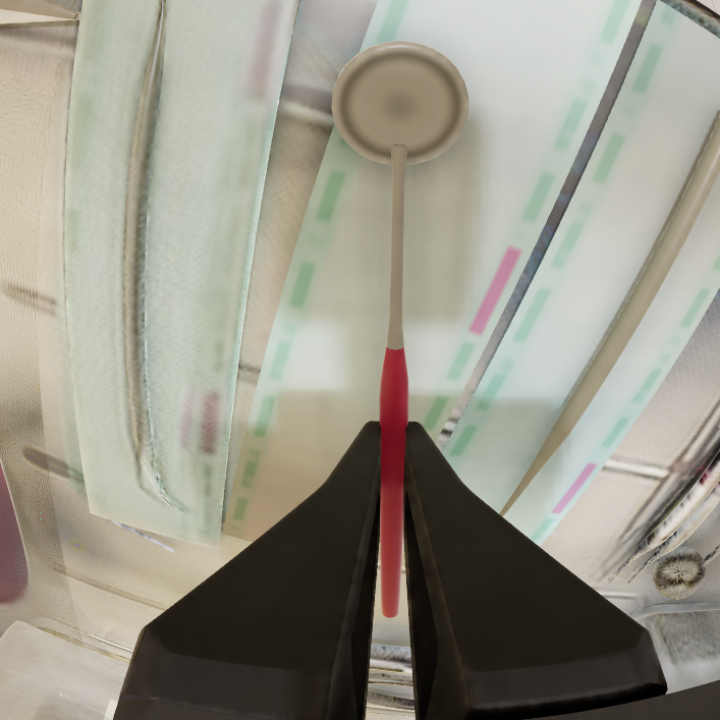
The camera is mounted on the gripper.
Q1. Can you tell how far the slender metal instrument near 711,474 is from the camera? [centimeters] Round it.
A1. About 14 cm.

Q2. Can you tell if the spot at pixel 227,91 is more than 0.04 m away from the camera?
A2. Yes.

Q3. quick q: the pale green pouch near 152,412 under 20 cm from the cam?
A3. Yes.

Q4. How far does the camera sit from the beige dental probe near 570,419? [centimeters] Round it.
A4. About 13 cm.

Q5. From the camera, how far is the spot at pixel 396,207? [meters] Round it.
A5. About 0.08 m.

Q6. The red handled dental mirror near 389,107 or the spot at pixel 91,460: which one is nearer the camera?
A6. The red handled dental mirror near 389,107.

